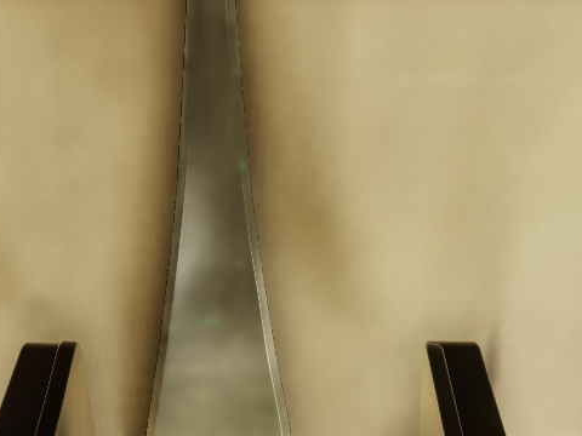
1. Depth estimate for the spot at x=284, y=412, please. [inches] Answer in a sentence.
As far as I can tell, the spot at x=284, y=412 is 4.8 in from the camera.
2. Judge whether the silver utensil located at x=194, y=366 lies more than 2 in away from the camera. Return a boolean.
True
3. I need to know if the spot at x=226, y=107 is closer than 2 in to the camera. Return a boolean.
False
